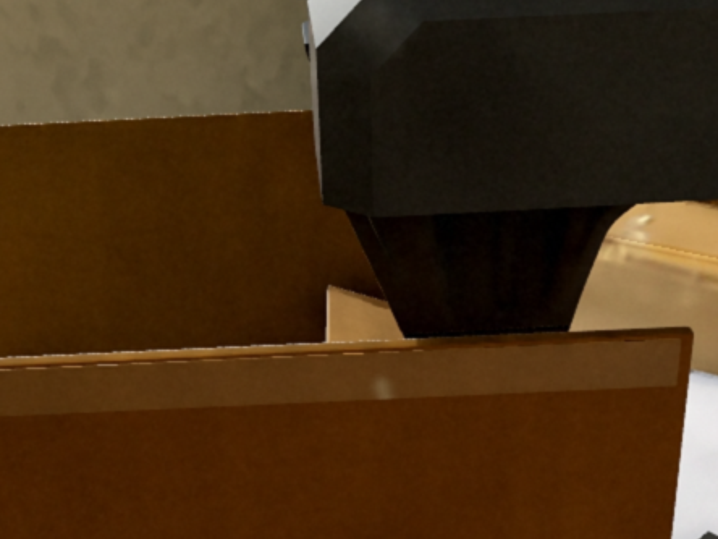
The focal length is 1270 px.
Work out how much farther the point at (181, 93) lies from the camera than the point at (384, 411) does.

around 199.4 cm

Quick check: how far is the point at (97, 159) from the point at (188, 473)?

around 13.7 cm

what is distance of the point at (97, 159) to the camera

around 30.7 cm

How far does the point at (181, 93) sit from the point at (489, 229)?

around 201.9 cm

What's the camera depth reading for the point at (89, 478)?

around 18.8 cm

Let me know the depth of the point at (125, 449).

around 18.6 cm

